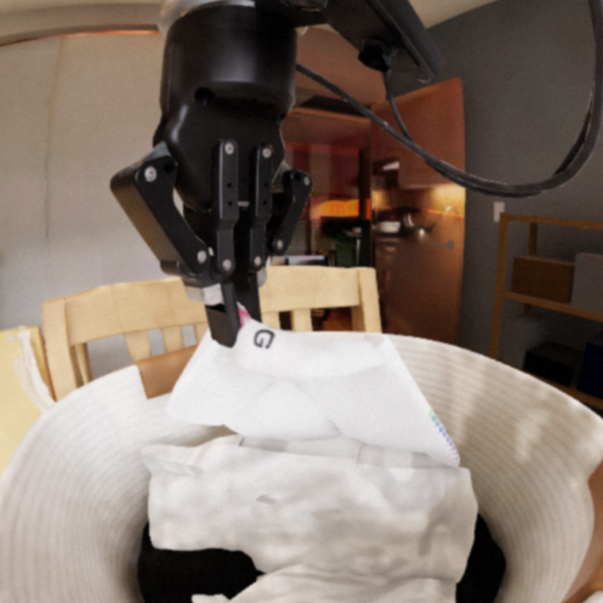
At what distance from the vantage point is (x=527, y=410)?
0.255 m

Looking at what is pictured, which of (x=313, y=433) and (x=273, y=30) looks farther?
(x=313, y=433)

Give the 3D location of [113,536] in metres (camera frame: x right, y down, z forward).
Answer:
(-0.189, 0.219, 0.248)

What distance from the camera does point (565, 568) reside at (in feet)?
0.404

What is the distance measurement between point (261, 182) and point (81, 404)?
248 millimetres

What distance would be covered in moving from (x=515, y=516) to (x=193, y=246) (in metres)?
0.340

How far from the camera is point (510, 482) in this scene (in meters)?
0.259

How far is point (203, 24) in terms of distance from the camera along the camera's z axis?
0.123 m

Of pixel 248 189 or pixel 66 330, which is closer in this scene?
pixel 248 189

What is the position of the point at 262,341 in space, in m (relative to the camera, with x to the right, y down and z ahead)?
(-0.020, 0.020, 0.177)

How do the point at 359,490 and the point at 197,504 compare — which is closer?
the point at 359,490

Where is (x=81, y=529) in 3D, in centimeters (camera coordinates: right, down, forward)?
(-18.5, 17.9, 20.2)

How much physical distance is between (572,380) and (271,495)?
148.5 centimetres

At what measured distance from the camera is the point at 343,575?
8.12 inches

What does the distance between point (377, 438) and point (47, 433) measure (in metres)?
0.271

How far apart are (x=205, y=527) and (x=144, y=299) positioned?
0.270m

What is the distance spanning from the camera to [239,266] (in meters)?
0.192

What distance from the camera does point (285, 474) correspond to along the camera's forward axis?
250mm

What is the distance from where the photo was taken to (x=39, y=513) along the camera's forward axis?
15.4 cm

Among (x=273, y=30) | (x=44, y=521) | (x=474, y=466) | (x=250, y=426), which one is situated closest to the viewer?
(x=273, y=30)

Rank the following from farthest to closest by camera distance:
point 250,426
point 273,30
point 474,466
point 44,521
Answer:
point 474,466
point 250,426
point 44,521
point 273,30

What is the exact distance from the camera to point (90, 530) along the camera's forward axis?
216 millimetres

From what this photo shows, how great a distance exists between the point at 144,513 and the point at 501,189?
1.416ft
